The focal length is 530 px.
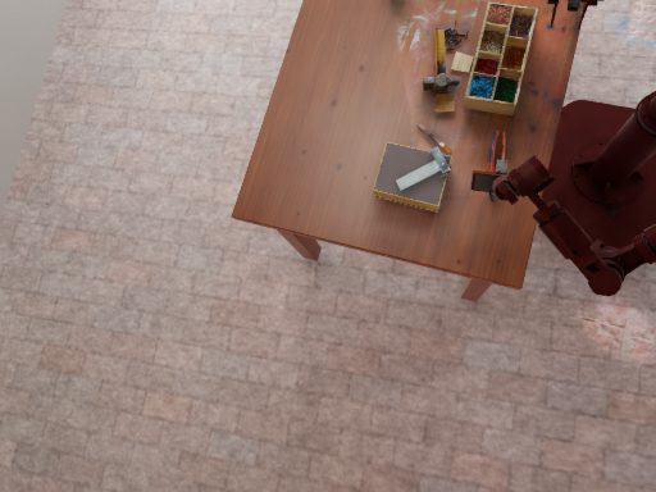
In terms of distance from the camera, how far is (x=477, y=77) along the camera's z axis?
4.979ft

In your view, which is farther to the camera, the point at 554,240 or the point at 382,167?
the point at 382,167

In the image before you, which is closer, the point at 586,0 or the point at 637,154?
the point at 586,0

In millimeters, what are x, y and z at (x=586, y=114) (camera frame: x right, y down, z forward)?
(1002, -510, 2051)

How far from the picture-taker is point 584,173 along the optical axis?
1.99 meters

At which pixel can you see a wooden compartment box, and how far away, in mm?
(500, 109), 1513 mm

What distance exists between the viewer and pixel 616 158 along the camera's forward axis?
1.75m

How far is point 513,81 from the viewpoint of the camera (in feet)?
5.02

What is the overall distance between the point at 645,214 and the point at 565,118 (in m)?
0.47

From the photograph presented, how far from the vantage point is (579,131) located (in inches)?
80.32

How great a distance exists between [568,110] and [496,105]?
0.74 metres

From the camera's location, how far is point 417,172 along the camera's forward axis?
147.2 cm

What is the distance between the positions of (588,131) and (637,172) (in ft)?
0.80

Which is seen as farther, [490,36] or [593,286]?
[490,36]

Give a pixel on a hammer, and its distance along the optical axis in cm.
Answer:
(443, 80), 155.1 cm

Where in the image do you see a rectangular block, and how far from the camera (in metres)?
(395, 167), 1.492 metres

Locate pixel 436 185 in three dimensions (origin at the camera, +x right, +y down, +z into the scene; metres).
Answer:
(0.299, -0.168, 1.461)

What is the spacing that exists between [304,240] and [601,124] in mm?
1226

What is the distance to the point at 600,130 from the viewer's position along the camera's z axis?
2029mm

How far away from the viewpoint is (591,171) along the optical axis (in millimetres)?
1966
